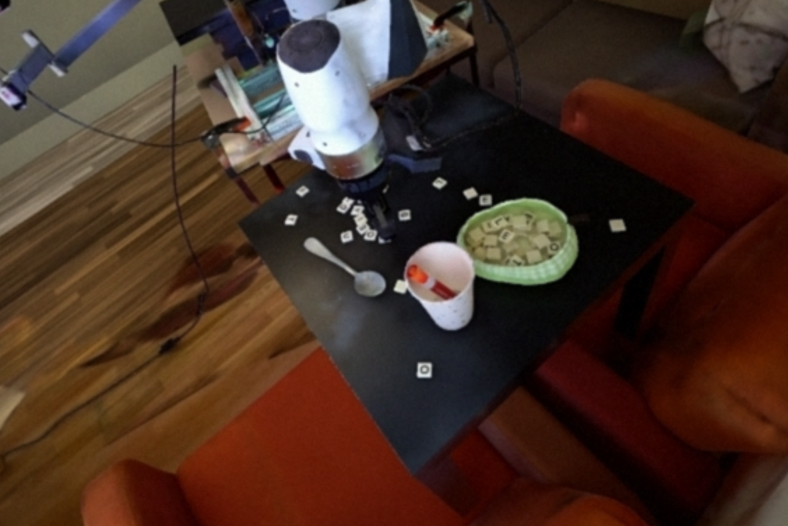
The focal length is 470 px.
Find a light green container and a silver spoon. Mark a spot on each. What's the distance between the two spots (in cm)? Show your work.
Light green container: at (535, 273), depth ~ 62.6 cm
Silver spoon: at (372, 287), depth ~ 72.2 cm
Gap across the image ~ 22.8 cm
Depth gap = 72.2 - 62.6 = 9.6 cm
Straight-line distance = sqrt(gap across the image**2 + depth gap**2) = sqrt(22.8**2 + 9.6**2) = 24.7 cm
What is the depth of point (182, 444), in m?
1.570
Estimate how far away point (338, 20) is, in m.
0.556
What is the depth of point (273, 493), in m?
0.980
